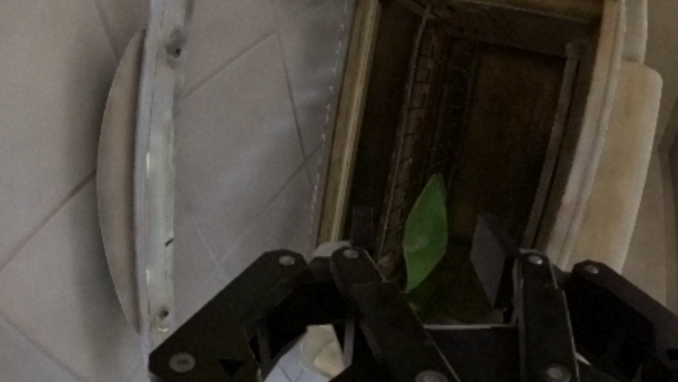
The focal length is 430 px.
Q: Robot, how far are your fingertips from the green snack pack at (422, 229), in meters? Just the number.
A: 0.177
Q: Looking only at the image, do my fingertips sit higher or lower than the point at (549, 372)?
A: higher
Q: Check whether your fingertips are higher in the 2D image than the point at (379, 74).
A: no
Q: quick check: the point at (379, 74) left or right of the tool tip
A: left
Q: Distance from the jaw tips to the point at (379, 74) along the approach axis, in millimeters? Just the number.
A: 173
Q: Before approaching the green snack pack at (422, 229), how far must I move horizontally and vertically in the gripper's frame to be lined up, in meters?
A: right by 0.024; down by 0.076
